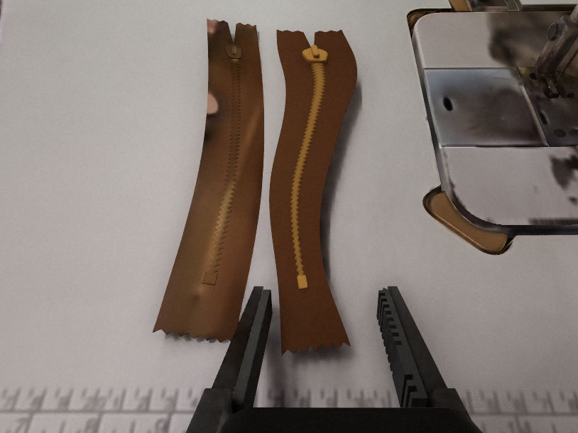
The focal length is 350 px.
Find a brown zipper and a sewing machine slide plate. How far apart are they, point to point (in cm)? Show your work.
Brown zipper: at (329, 63), depth: about 19.9 cm
Sewing machine slide plate: at (479, 94), depth: about 20.4 cm
Offset in the image plane: about 8.9 cm
Depth offset = 20.4 - 19.9 = 0.5 cm
Total distance = sqrt(offset in the image plane^2 + depth offset^2) = sqrt(8.9^2 + 0.5^2) = 8.9 cm
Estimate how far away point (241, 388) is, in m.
0.088
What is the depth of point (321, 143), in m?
0.171
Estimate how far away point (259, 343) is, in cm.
10.7
